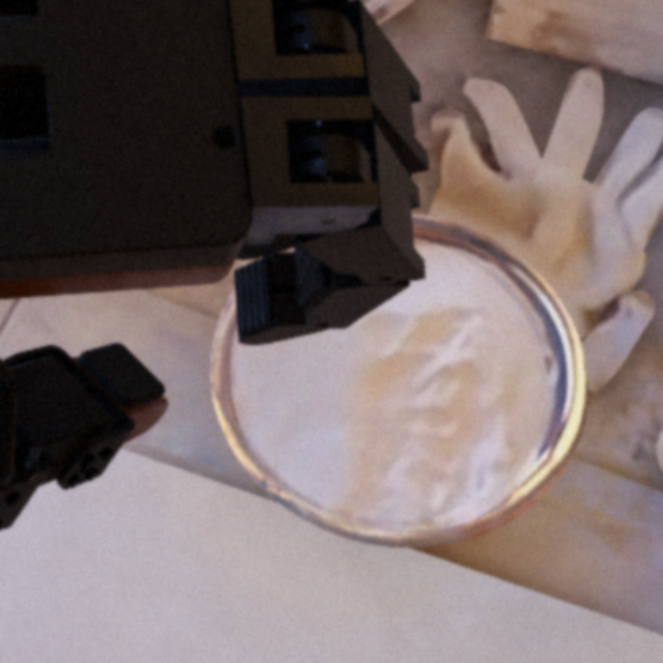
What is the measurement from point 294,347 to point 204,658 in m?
0.128

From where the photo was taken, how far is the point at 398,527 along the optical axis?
51.9cm

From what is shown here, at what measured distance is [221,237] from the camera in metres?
0.287

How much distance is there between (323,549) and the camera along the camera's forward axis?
0.538 metres

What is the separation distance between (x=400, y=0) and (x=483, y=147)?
3.83 inches

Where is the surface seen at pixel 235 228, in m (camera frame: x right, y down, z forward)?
(-0.021, -0.022, 0.288)

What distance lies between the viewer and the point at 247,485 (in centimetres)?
56.2

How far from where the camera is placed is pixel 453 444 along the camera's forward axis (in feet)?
1.746

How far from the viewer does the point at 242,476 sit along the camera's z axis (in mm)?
564

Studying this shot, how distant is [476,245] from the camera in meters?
0.574

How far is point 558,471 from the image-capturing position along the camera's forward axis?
0.524 m

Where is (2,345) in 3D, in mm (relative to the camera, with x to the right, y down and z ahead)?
(-146, 6, 586)

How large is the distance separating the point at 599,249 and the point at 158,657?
273mm

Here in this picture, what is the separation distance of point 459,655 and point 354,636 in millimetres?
42

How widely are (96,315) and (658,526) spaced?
0.261m

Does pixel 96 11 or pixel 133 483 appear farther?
pixel 133 483

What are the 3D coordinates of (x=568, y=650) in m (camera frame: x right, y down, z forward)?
(0.093, 0.126, 0.526)

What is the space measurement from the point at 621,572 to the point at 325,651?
131 millimetres

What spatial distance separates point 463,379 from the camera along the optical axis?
544 mm
